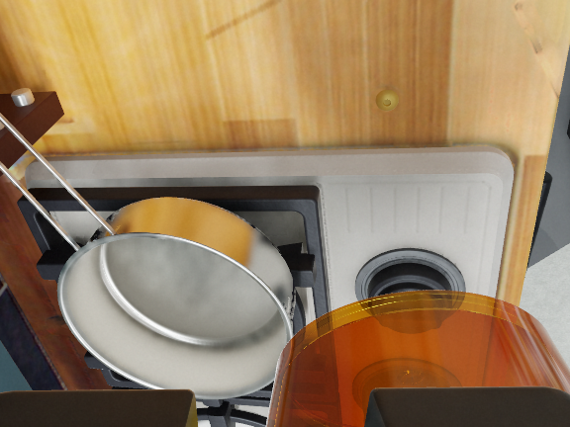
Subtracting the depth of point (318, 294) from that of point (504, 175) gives -3.9 centimetres.
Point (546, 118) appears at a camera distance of 21.8 centimetres.
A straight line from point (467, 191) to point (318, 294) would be 8.5 centimetres long.
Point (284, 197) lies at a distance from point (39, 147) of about 12.8 centimetres.
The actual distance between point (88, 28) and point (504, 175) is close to 18.2 centimetres.
